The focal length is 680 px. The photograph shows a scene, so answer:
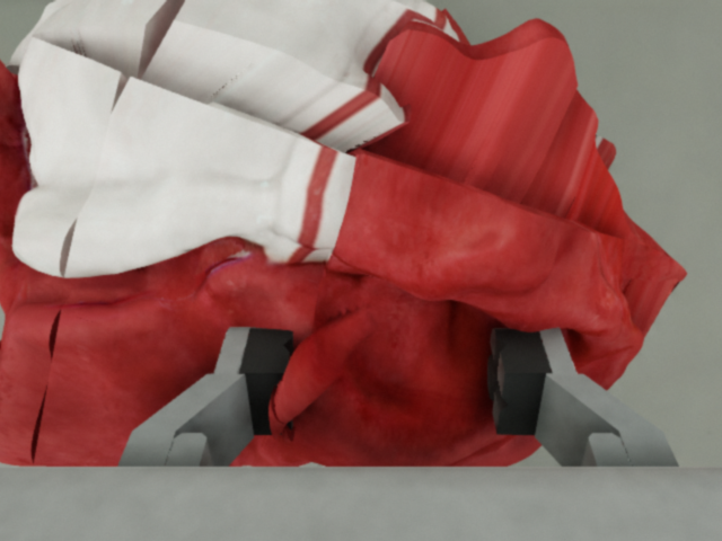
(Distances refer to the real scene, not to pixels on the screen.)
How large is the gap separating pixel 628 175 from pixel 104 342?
0.271 m

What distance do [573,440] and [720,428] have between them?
0.265 meters

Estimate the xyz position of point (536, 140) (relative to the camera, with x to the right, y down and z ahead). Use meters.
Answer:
(0.043, -0.032, 0.166)

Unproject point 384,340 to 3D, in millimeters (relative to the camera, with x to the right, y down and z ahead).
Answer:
(5, 16, 155)

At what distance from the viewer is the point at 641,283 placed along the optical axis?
17.8 centimetres

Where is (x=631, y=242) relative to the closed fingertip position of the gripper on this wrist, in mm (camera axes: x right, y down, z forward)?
(62, -25, 17)

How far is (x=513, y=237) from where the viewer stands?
0.129 m

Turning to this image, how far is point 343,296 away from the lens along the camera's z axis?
14.9 centimetres

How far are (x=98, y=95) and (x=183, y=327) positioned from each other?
0.178 ft

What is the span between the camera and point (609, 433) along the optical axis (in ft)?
0.390

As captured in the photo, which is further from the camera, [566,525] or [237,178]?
[237,178]

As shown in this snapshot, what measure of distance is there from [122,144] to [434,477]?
3.80 inches

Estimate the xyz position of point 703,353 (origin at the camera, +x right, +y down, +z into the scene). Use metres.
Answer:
(0.176, 0.043, 0.344)

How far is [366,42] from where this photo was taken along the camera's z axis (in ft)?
0.561

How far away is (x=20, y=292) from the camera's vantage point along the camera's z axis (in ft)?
0.534

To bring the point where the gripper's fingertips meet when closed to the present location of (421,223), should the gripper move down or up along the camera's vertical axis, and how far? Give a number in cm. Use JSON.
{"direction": "up", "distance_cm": 2.7}

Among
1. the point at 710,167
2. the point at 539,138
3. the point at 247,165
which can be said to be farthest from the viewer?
the point at 710,167

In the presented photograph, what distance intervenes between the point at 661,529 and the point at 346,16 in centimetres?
13.1

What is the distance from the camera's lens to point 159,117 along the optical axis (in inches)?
5.67

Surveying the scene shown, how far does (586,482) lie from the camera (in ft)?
0.330

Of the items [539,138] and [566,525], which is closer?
[566,525]

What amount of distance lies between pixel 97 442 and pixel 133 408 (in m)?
0.014

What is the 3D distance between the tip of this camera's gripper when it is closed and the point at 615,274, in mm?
57

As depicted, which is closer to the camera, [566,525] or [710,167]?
[566,525]

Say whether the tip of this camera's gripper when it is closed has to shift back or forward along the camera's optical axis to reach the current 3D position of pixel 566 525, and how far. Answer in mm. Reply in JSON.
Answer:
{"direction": "back", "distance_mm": 62}

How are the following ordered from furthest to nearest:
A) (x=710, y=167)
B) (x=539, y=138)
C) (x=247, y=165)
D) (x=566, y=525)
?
1. (x=710, y=167)
2. (x=539, y=138)
3. (x=247, y=165)
4. (x=566, y=525)

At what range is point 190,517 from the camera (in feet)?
0.318
